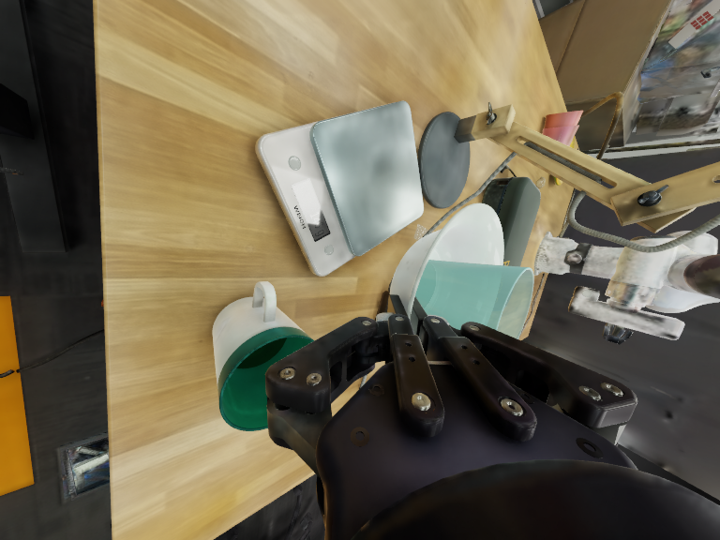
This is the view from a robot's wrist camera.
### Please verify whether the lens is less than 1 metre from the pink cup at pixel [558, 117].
Yep

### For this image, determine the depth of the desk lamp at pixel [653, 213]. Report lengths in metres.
I'd estimate 0.199 metres.

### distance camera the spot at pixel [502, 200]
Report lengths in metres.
0.453 metres from the camera.

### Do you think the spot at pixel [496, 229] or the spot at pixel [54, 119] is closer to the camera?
Looks like the spot at pixel [496, 229].

